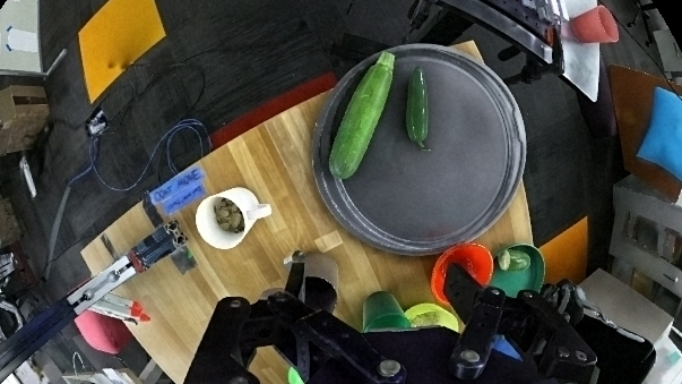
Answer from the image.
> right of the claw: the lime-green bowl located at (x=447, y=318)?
Yes.
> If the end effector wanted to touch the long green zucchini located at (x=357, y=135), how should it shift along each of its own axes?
0.8 centimeters right; 8.9 centimeters up; 19.9 centimeters forward.
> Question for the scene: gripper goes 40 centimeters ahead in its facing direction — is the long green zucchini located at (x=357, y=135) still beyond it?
No.
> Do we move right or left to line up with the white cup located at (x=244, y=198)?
Left.
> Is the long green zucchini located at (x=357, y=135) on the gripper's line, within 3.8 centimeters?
No.
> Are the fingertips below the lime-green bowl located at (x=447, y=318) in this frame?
No.
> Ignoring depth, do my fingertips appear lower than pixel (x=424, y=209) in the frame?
Yes.
